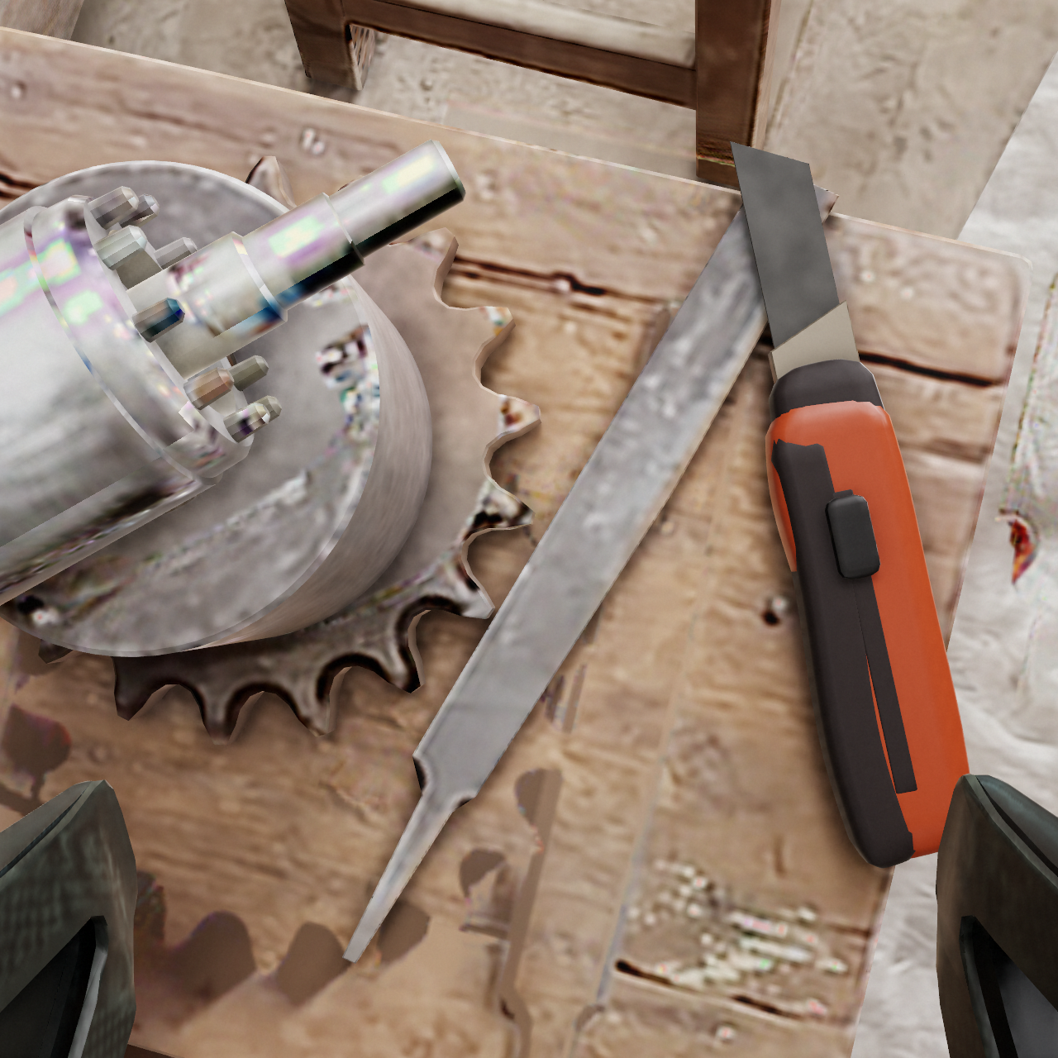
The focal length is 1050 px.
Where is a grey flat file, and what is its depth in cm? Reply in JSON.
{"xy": [545, 612], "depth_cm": 26.7}
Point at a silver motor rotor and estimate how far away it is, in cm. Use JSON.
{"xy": [116, 393], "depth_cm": 15.9}
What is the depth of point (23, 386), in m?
0.156
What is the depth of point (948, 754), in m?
0.247
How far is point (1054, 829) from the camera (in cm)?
8.6
